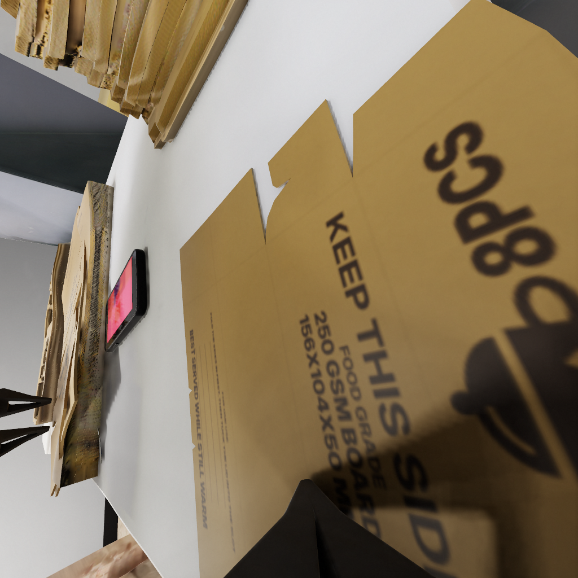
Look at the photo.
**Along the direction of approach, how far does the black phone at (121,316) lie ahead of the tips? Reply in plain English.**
20.6 centimetres.

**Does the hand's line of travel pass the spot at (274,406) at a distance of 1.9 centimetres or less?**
no

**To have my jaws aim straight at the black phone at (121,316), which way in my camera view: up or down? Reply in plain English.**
Should be up.

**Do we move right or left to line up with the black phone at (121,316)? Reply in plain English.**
From what I can see, left.

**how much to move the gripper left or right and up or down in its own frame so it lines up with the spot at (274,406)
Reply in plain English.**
Go 1.3 centimetres to the left and 2.7 centimetres up.

